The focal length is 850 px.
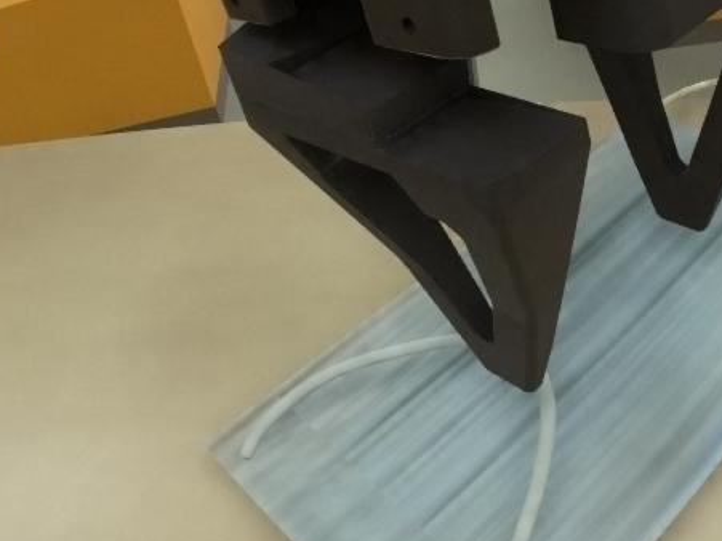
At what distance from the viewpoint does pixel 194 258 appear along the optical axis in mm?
256

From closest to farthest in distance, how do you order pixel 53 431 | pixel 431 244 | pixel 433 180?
1. pixel 433 180
2. pixel 431 244
3. pixel 53 431

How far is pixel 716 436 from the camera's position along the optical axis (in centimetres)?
17.6

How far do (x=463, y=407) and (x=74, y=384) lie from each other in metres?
0.109

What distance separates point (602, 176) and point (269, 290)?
0.340 ft

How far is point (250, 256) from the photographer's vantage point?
25.2 cm

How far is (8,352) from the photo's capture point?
0.793 feet

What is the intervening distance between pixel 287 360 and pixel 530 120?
12.1 centimetres

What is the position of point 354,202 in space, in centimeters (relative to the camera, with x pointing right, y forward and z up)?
(-0.1, 15.7, 1.3)

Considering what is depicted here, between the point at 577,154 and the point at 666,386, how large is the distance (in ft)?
0.314

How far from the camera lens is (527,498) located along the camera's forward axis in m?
0.169

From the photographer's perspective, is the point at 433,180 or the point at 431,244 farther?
the point at 431,244

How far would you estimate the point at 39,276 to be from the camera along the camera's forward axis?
0.265 m

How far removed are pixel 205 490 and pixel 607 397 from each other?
0.097 m

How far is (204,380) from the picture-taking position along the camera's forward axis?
0.721 ft

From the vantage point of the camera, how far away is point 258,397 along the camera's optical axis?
21.2 cm

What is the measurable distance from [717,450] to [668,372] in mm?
25

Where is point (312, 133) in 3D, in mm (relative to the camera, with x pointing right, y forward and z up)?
(-8, 134, 22)

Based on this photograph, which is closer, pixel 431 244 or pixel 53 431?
pixel 431 244

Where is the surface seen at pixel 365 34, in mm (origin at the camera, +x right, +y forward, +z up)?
(1, 142, 40)

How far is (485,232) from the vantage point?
0.116 m

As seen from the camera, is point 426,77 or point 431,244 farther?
point 431,244

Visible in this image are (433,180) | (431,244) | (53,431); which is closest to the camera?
(433,180)
